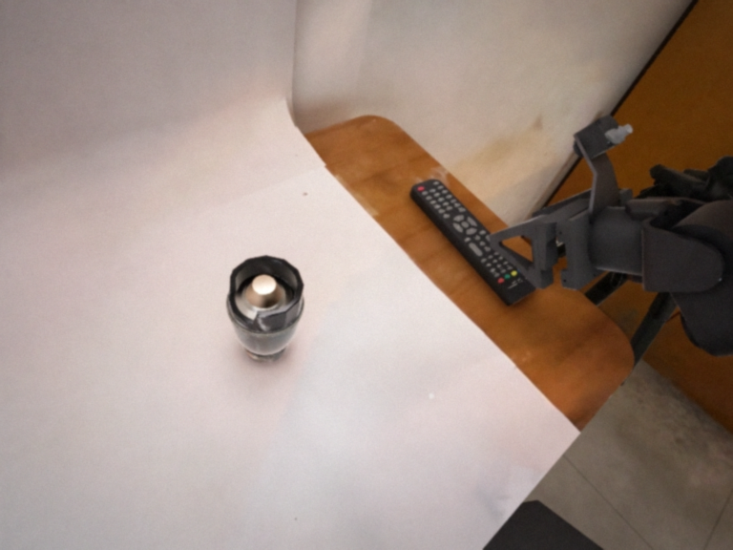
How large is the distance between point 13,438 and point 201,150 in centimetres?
33.2

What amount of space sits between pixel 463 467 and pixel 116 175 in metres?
0.452

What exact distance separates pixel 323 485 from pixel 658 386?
1406 millimetres

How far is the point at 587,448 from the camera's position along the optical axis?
120.0cm

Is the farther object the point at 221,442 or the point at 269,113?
the point at 269,113

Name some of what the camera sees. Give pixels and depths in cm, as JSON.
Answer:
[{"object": "glass container", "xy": [278, 331], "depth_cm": 34.0}, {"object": "black remote control", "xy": [491, 268], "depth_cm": 50.2}]

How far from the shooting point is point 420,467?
37.5 centimetres

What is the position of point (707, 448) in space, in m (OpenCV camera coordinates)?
(1.002, 0.509, 1.272)

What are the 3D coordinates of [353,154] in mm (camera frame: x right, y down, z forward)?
(-18, -169, 605)

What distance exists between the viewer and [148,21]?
385mm

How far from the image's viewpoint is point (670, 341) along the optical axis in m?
1.315

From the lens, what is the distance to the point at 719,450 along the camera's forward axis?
1.275 meters

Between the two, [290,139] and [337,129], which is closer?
[290,139]

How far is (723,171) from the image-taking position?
0.445m

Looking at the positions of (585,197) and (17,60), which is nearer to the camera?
(17,60)

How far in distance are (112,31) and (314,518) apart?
1.438 ft

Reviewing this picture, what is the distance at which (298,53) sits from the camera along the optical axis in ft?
1.693

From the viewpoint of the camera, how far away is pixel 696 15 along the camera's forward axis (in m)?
0.938
